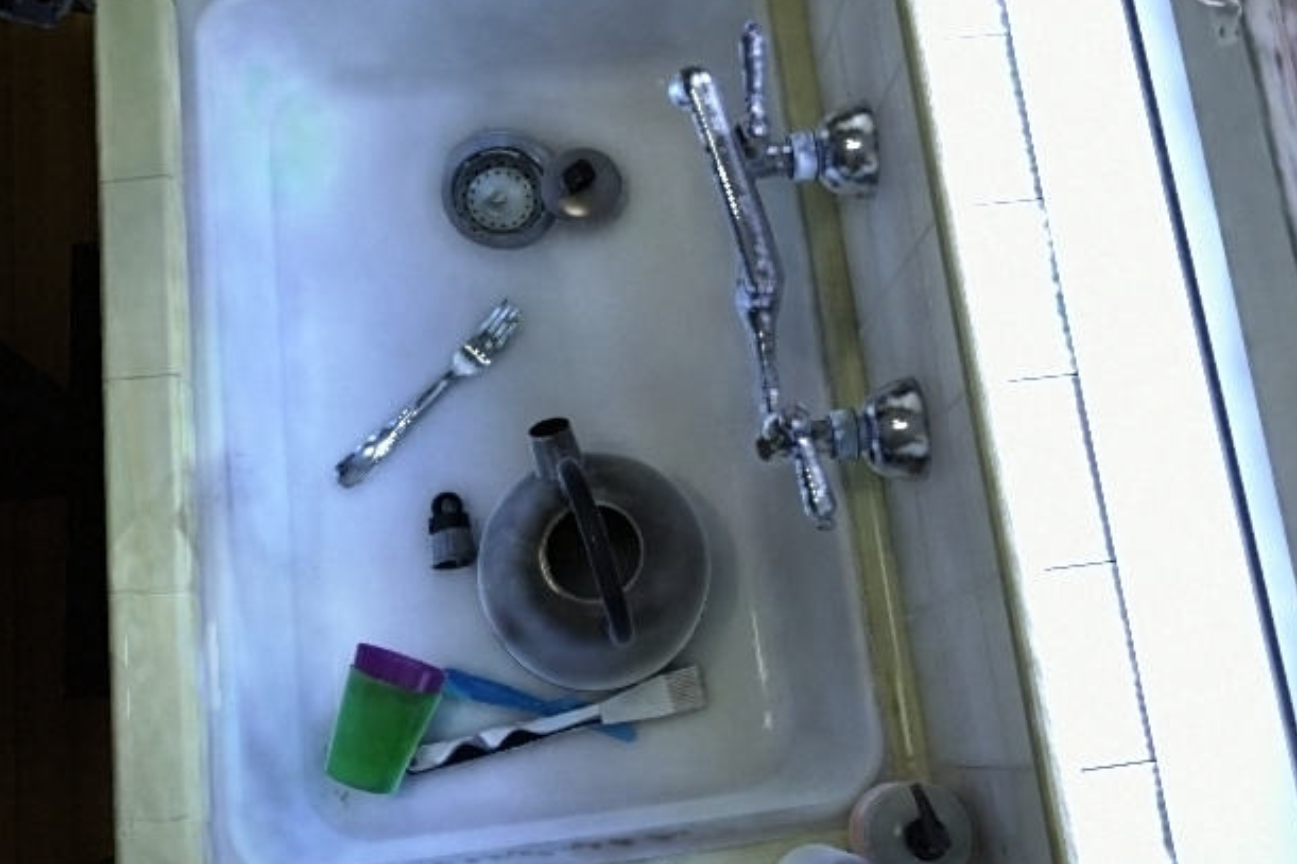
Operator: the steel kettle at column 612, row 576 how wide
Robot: The steel kettle at column 612, row 576: about 0.186 metres.
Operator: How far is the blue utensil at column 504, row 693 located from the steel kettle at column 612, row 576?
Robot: It comes to 0.245 metres.
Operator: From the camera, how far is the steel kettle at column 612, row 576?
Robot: 1.032 metres from the camera.
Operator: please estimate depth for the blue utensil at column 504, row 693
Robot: 1.217 metres from the camera.
